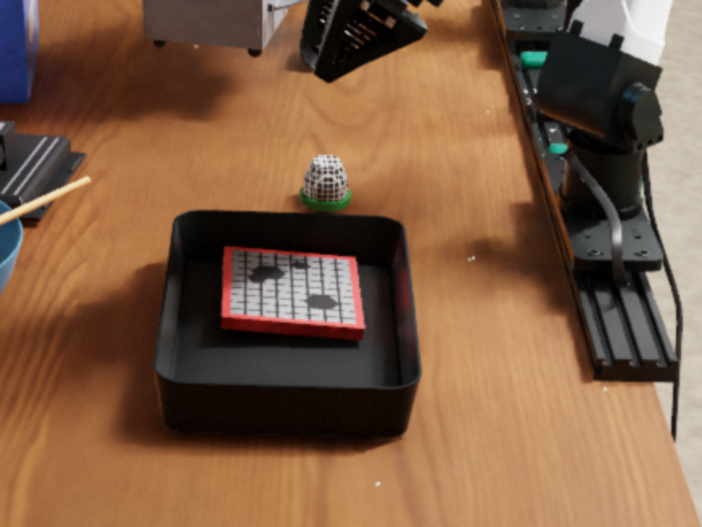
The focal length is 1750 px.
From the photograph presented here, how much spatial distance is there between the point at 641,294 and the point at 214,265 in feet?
1.12

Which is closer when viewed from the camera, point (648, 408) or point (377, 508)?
point (377, 508)

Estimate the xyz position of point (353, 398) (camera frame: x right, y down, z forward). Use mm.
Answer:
(2, 91, 1180)

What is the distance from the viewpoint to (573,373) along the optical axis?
129.4 cm

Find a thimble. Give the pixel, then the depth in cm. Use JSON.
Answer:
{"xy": [334, 190], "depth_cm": 150.9}

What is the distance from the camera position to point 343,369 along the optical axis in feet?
4.19

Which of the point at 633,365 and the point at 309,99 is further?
the point at 309,99

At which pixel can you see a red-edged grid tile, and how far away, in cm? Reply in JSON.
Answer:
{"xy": [253, 292], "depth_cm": 133.2}

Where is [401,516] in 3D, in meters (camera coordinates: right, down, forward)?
(0.033, 0.163, 1.127)

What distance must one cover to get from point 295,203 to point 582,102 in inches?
11.56

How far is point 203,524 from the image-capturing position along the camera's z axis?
3.645 ft

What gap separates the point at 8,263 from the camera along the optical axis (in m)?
1.31

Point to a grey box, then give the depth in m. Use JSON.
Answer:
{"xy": [210, 13], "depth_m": 1.627}

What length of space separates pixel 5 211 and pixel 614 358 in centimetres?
49.0

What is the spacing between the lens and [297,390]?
1.18 metres

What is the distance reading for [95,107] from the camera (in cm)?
169.7

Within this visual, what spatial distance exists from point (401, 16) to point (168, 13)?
20.52 inches

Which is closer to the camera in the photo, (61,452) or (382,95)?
(61,452)

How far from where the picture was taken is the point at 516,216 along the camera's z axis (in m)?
1.52

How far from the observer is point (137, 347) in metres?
1.30
